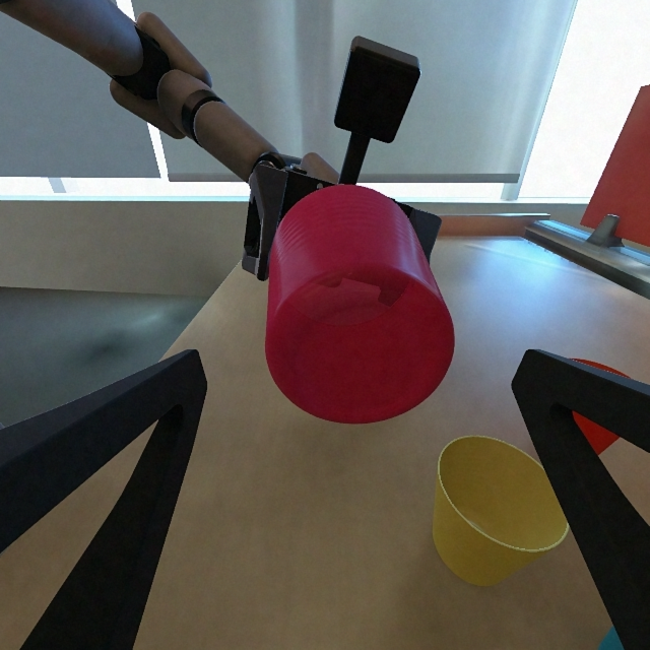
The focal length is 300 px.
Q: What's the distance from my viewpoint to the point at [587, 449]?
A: 6.9 cm
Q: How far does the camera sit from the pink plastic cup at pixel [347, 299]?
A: 7.4 cm
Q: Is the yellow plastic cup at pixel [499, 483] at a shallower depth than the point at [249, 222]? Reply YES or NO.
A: NO
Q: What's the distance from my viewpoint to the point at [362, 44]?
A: 16.4 cm
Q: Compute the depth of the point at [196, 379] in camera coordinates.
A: 8.0 cm
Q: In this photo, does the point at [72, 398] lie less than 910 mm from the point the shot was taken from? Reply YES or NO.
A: NO
